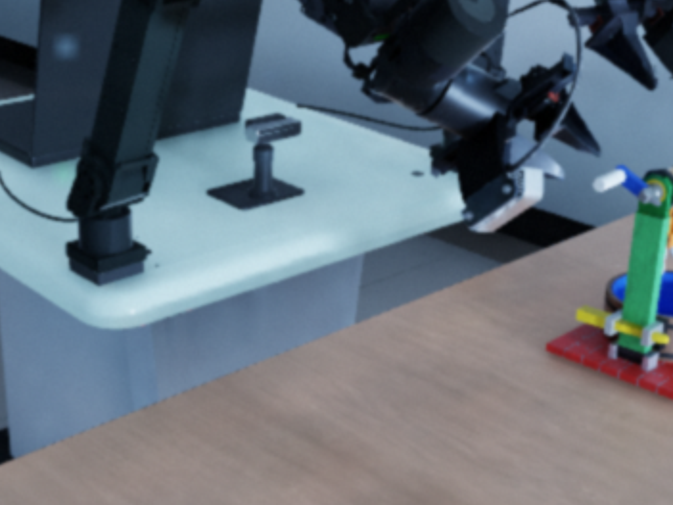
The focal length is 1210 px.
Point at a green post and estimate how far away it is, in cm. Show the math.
Pixel: (649, 269)
Endpoints: (637, 324), (658, 175)
Size in the image = √((658 − 637)² + (324 − 175)²) = 150 px
True size ≈ 14.3 cm
Distance from the camera = focal length × true size ÷ size in the image = 1210 × 14.3 ÷ 150 = 115.4 cm
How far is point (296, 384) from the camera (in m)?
1.133
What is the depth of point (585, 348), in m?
1.175
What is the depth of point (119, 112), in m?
1.241
